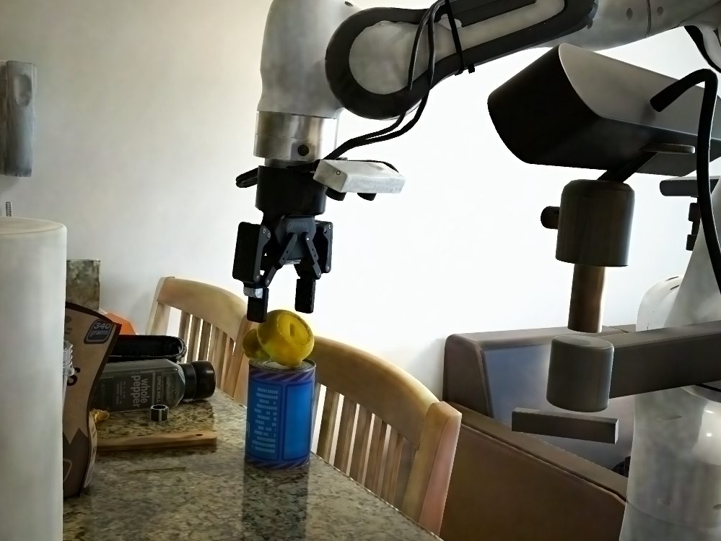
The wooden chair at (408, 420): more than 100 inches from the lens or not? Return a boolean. False
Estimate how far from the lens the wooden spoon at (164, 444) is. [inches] 38.0 inches
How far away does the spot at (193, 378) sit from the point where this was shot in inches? 44.8 inches
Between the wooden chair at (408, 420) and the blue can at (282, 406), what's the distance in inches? 7.2 inches
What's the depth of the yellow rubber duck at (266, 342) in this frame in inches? 35.7 inches
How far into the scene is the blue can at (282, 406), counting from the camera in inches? 36.0 inches
